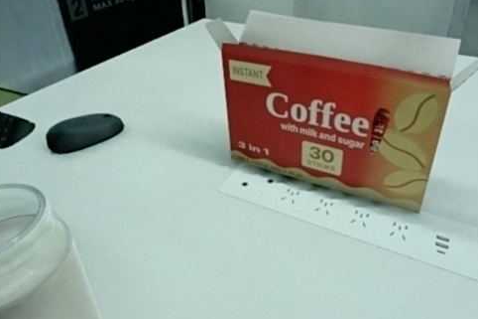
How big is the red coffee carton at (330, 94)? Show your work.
Physical size: about 24.3 cm
Edge pixels: (222, 63), (442, 127)
Size in the image = sqrt((442 - 222)^2 + (127 - 63)^2) = 229 px
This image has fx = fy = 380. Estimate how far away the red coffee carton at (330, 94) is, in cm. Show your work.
Depth = focal length * physical size / size in the image = 380 * 24.3 / 229 = 40.3 cm
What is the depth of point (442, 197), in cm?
45.5
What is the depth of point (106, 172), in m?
0.500
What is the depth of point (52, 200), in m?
0.455
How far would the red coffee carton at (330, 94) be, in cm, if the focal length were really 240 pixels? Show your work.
Depth = focal length * physical size / size in the image = 240 * 24.3 / 229 = 25.5 cm
